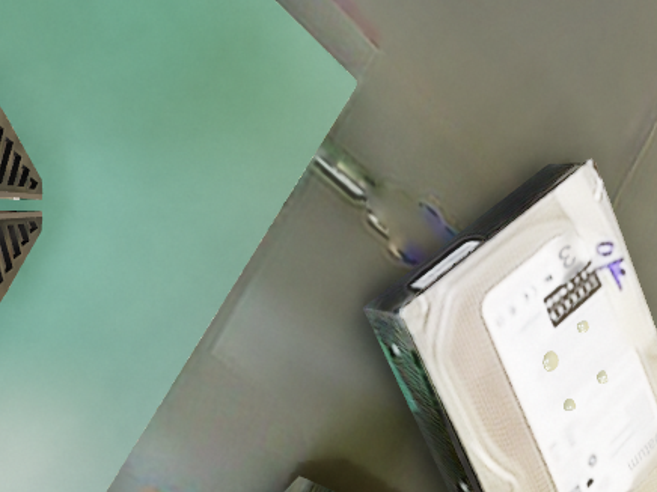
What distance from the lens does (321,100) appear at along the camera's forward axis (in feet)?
0.98

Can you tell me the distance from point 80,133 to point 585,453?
0.21 meters

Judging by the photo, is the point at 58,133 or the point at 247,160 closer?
the point at 58,133

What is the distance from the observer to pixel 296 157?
0.30 m

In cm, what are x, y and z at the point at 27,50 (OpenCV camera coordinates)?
(-7.6, -5.0, 24.9)

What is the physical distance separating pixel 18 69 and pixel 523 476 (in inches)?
8.06

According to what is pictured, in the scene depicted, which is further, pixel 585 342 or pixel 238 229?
pixel 585 342

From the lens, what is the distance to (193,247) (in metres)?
0.28

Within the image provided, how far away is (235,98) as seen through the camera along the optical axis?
0.28 meters

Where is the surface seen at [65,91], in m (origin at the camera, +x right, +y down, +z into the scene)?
(-0.068, -0.040, 0.255)

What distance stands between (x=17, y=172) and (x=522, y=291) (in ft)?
0.60

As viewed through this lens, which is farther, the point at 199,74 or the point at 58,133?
the point at 199,74

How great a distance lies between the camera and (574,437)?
34.1 cm

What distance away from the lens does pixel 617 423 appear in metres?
0.35

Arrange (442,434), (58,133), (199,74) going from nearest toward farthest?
1. (58,133)
2. (199,74)
3. (442,434)

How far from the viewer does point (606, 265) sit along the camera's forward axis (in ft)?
1.14

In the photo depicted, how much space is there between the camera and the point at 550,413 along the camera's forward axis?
33.3cm

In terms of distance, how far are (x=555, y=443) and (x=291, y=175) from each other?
13.2 cm

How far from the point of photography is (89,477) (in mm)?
264

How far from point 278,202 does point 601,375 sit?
13.7cm

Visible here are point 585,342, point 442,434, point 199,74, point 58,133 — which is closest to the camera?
point 58,133

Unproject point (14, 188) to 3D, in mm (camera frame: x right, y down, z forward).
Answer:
(-62, -11, 193)

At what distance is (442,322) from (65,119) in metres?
0.13
